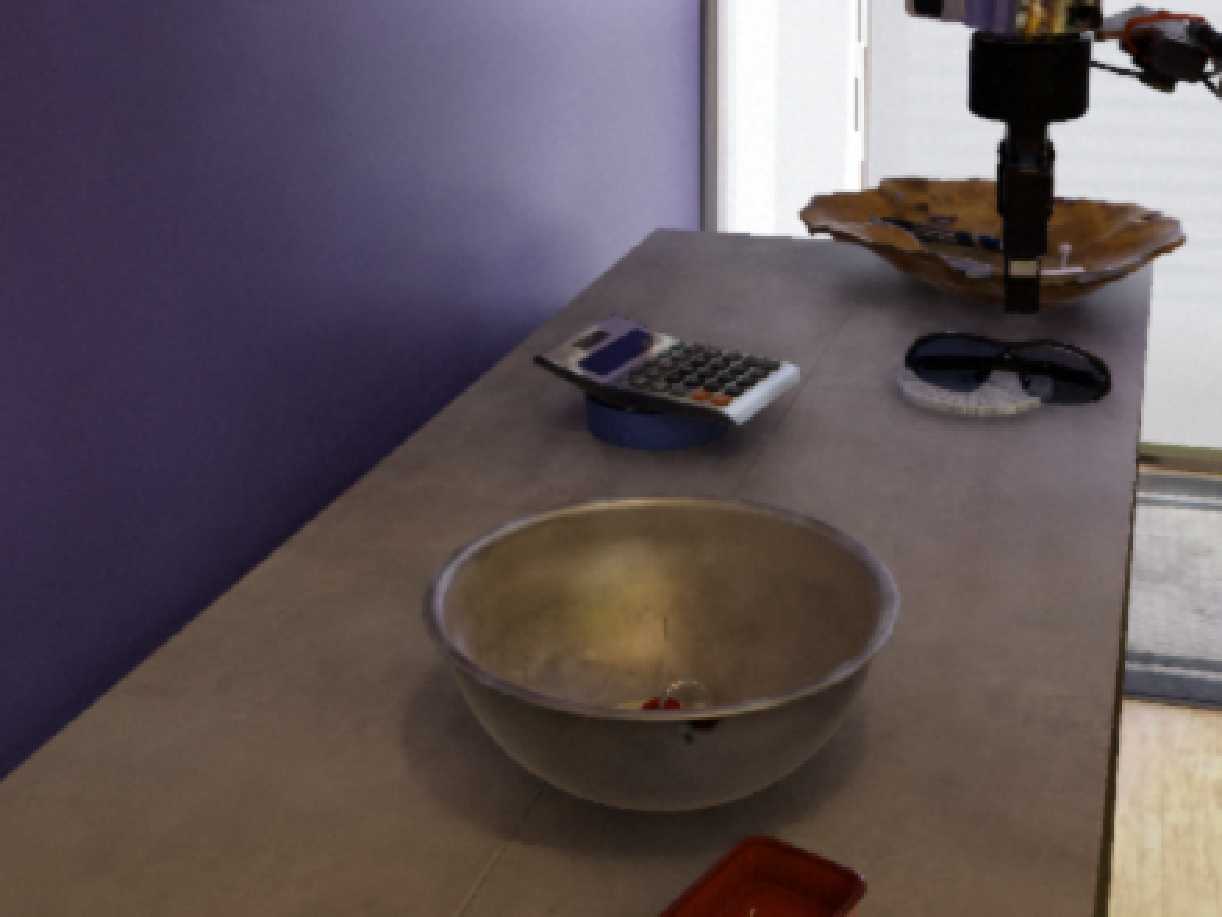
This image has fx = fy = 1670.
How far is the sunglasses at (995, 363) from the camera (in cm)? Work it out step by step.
Actual span ≈ 13.5 cm
Edges: (908, 352), (1110, 379)
Apparent span = √((1110 − 908)² + (379 − 352)²) = 204 px
Depth = focal length × actual span / apparent span = 1670 × 13.5 / 204 = 110.5 cm
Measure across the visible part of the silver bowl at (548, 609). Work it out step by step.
Actual span ≈ 17.2 cm
Edges: (439, 653), (879, 653)
Apparent span = 879 − 439 = 440 px
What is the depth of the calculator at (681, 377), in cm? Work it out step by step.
Actual span ≈ 14.6 cm
Edges: (561, 344), (772, 402)
Apparent span = √((772 − 561)² + (402 − 344)²) = 219 px
Depth = focal length × actual span / apparent span = 1670 × 14.6 / 219 = 111.3 cm
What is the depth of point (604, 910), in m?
0.623
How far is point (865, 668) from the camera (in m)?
0.665
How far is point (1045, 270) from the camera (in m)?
1.320
